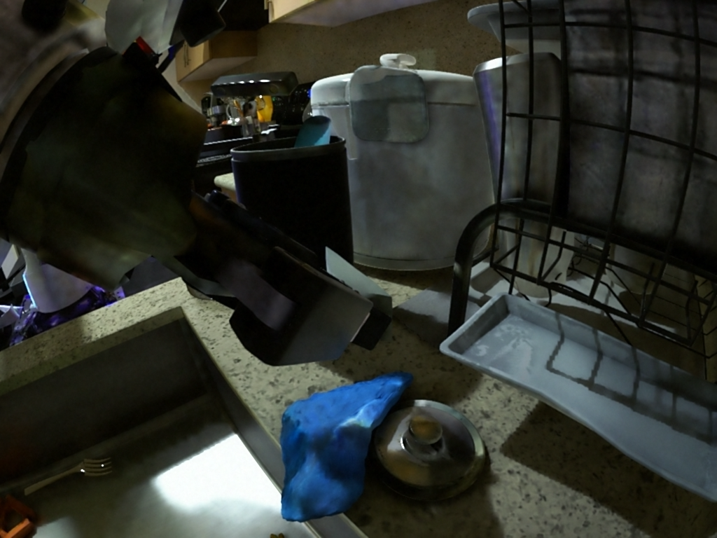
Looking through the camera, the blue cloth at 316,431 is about 196 millimetres away.
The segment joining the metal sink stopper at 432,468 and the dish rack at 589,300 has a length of 133 millimetres.
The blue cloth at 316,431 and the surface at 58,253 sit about 174 millimetres from each other.
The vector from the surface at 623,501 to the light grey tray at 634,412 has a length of 73 millimetres.
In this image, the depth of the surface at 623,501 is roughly 138 millimetres.
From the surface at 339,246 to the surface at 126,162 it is 225 millimetres.
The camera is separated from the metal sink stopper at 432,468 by 182 millimetres.
